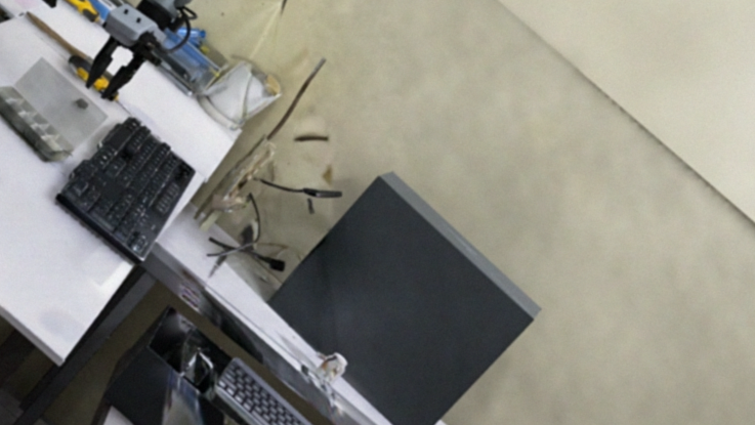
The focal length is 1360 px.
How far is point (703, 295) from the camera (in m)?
2.471
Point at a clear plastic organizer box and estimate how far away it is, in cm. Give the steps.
Position in the image: (66, 109)
Edge pixels: (18, 80), (81, 144)
Apparent size = √((81 − 18)² + (144 − 80)²) = 90 px
True size ≈ 12.4 cm
Distance = focal length × true size / apparent size = 1360 × 12.4 / 90 = 187.4 cm
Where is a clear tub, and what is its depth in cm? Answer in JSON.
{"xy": [190, 58], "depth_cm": 243.6}
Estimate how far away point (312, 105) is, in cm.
252.2
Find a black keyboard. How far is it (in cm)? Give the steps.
Position in the image: (129, 177)
Edge pixels: (92, 156), (168, 218)
Apparent size = √((168 − 92)² + (218 − 156)²) = 98 px
True size ≈ 13.4 cm
Distance = focal length × true size / apparent size = 1360 × 13.4 / 98 = 186.0 cm
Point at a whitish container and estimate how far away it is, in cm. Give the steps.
Position in the image: (232, 102)
Edge pixels: (222, 76), (253, 115)
Apparent size = √((253 − 222)² + (115 − 76)²) = 50 px
True size ≈ 9.0 cm
Distance = focal length × true size / apparent size = 1360 × 9.0 / 50 = 244.8 cm
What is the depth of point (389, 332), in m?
2.361
